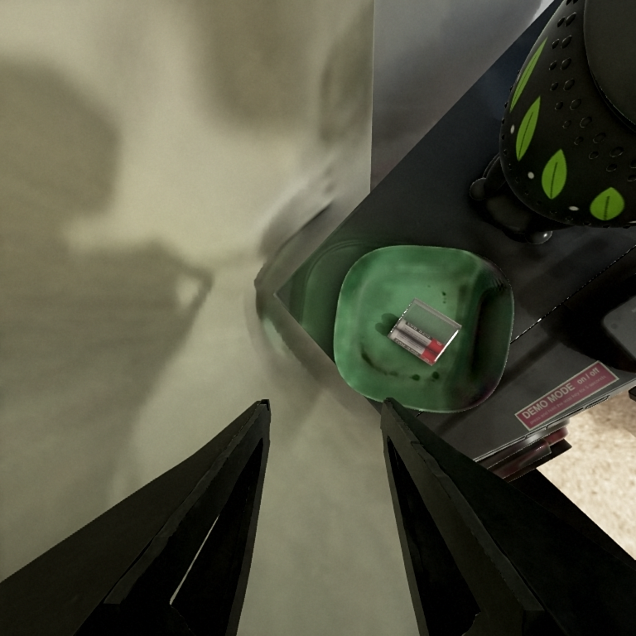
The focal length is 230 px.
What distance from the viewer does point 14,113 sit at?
7.9 centimetres

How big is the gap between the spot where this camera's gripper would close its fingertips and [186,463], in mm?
52

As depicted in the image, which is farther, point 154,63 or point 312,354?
point 312,354

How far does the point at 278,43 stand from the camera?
0.11 meters

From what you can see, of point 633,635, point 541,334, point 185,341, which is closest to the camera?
point 633,635

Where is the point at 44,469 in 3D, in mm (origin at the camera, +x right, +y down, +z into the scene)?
(-101, 56, 85)

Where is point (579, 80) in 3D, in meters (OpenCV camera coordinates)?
(0.103, -0.094, 0.091)

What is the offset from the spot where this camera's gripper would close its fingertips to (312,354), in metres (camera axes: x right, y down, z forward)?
(-0.013, 0.028, 0.328)

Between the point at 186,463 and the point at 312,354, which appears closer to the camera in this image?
the point at 186,463

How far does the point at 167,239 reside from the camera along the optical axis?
0.15m

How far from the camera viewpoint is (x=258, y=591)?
0.320 feet

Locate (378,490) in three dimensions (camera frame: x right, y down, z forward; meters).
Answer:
(0.050, 0.145, 0.193)

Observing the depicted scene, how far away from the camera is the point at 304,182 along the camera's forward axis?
21.1 cm

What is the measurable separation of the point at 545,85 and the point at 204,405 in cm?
25.0

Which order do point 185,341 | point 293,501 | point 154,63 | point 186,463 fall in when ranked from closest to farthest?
point 186,463 → point 154,63 → point 293,501 → point 185,341

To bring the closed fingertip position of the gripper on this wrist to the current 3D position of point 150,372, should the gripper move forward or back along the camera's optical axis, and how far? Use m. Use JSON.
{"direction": "forward", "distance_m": 0.046}

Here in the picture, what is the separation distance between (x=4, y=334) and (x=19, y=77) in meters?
0.09

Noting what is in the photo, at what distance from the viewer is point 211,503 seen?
0.160 feet

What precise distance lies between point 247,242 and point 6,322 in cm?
16.7

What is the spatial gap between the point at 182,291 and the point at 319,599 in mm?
198

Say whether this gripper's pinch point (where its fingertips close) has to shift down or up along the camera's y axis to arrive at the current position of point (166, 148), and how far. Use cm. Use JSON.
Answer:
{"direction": "up", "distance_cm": 12.6}

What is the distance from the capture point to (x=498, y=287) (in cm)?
18.1

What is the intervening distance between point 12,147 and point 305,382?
28.5cm

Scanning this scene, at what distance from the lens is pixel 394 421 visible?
7.4cm

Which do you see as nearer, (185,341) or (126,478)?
(126,478)

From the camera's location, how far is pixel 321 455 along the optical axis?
0.20 metres

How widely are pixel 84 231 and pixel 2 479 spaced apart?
103mm
